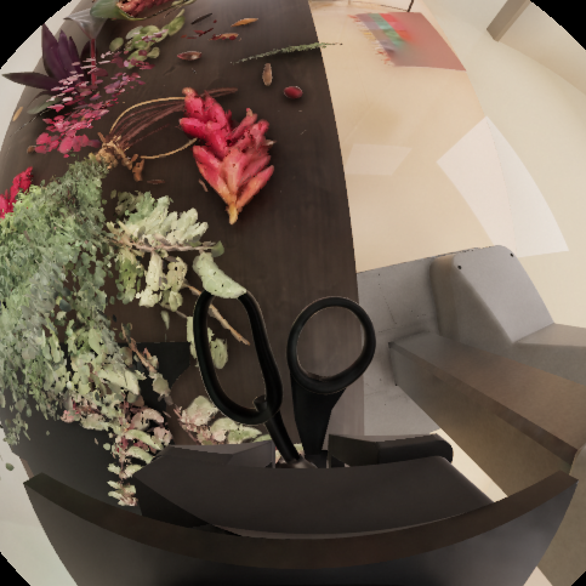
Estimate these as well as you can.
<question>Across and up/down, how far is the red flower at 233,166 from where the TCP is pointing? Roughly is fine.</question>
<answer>Shift 2 in to the left and 6 in up.</answer>
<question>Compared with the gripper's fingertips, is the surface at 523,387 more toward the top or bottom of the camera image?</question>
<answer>The surface at 523,387 is closer to the top edge than the gripper's fingertips.</answer>
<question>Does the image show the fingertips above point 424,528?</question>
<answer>Yes.</answer>
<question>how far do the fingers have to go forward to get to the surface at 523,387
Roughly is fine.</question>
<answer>5 in in the pointing direction.</answer>
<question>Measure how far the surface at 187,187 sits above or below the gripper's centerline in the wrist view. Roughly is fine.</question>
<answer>That's 6 in up, gripper frame.</answer>
